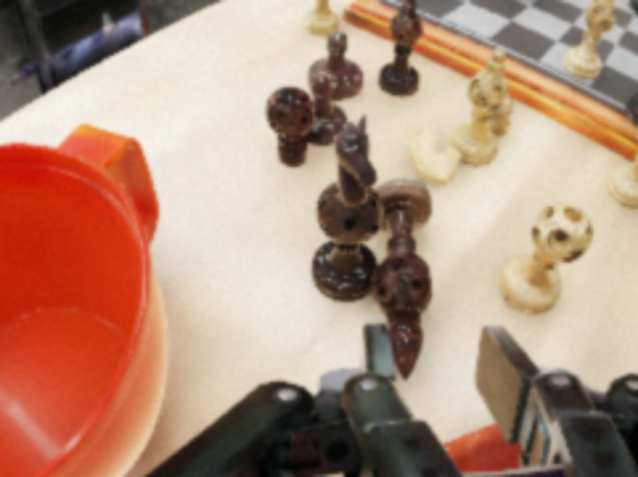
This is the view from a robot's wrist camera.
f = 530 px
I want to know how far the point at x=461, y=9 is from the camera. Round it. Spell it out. Thirty-seven centimetres
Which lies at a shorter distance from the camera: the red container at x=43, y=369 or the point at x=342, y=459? The point at x=342, y=459
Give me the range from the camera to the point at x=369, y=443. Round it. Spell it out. Nine centimetres
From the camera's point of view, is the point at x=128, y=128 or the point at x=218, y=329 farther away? The point at x=128, y=128
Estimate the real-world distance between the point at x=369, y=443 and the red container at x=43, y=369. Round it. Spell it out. Seventeen centimetres
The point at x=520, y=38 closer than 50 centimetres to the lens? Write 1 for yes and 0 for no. 1
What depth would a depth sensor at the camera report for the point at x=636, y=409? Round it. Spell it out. Ten centimetres
